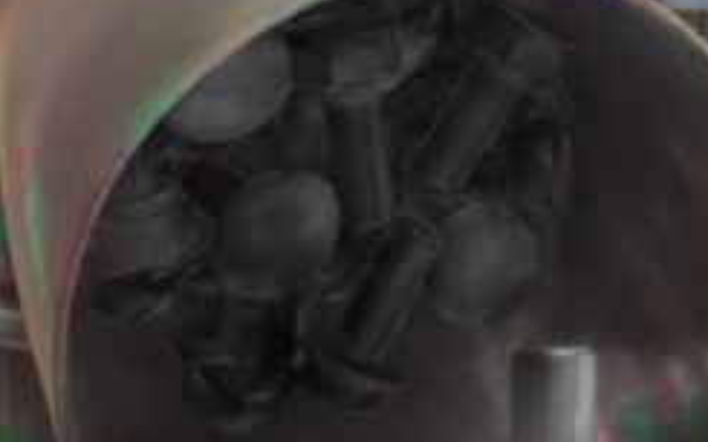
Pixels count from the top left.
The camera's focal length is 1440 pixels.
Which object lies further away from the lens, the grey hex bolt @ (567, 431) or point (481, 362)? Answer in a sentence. Point (481, 362) sits farther back.
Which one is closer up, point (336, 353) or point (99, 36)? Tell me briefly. Should be point (99, 36).
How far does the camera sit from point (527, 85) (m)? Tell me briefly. 0.250 metres.
